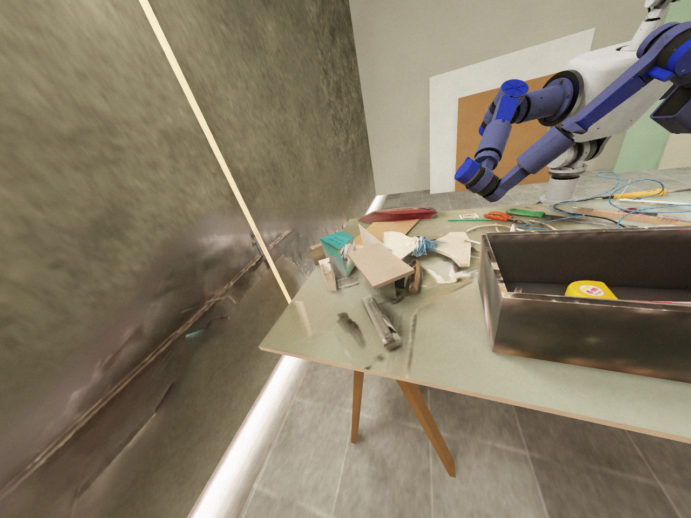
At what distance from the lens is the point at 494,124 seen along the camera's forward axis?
65.8cm

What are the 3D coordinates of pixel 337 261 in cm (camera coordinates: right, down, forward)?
(-2.9, 0.8, 73.0)

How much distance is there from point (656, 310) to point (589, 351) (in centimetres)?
11.1

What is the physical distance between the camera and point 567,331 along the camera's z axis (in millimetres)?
341

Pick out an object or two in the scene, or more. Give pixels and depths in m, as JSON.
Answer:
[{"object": "bow-tie-shaped board", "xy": [407, 246], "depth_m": 0.715}, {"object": "tan board", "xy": [377, 258], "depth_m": 0.615}, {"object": "long grey bar", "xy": [372, 307], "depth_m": 0.527}, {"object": "dark red tapered bag", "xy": [416, 213], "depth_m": 0.975}]

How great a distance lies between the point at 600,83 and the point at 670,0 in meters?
0.213

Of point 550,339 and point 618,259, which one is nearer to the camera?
point 550,339

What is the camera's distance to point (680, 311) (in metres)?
0.271

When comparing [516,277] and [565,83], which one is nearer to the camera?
[516,277]

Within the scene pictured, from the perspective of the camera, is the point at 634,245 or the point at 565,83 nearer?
the point at 634,245

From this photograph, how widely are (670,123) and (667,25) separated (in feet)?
0.666

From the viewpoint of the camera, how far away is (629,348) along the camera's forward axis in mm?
324

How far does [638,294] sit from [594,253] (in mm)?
125

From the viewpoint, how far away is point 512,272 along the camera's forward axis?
1.764 ft

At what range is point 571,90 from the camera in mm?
713

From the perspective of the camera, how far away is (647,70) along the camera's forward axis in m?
0.398

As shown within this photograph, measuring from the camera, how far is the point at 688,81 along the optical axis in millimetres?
425

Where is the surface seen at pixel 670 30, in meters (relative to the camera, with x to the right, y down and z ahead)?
(0.568, -0.400, 0.370)
